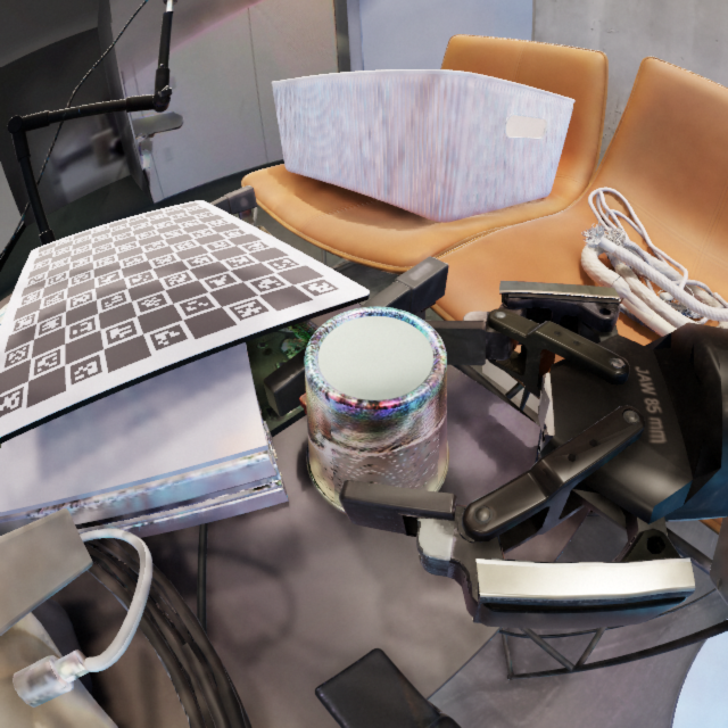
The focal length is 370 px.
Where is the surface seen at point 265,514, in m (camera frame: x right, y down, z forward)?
(-0.045, 0.069, 0.157)

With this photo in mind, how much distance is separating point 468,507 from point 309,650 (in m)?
0.089

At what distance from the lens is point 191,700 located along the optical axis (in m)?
0.082

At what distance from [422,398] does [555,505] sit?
2.14 inches

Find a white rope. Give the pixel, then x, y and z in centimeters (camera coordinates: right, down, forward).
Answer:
(666, 256), at (39.5, -14.1, 35.8)

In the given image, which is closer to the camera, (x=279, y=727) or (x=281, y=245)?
(x=279, y=727)

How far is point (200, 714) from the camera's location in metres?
0.079

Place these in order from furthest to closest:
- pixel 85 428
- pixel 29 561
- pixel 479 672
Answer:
pixel 479 672, pixel 85 428, pixel 29 561

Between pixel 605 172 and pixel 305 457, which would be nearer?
pixel 305 457

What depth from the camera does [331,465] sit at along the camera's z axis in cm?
14.2

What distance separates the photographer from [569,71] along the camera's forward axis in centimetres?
41.3

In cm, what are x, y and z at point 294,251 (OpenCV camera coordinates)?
(-4.5, -7.2, 22.8)

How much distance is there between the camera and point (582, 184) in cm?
47.4

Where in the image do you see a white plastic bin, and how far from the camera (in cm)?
(415, 163), 34.2 cm

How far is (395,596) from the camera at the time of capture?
129 millimetres

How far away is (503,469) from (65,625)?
0.712 ft

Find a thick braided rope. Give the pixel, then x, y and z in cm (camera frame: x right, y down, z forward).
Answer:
[678, 292], at (32.4, -7.3, 28.0)

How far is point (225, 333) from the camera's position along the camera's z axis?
0.491 ft

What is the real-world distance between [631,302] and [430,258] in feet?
0.679

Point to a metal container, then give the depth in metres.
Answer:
(356, 365), 0.133 metres

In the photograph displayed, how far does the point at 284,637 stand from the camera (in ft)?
0.381
